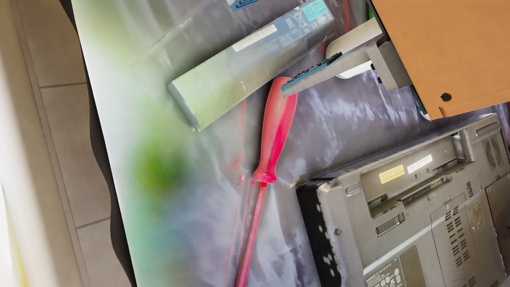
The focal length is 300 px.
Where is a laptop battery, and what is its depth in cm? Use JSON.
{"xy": [204, 92], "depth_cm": 24.9}
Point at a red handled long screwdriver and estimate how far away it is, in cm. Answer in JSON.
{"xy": [275, 108], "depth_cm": 27.9}
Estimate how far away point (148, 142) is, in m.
0.243
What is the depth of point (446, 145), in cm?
40.8
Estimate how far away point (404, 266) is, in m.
0.312
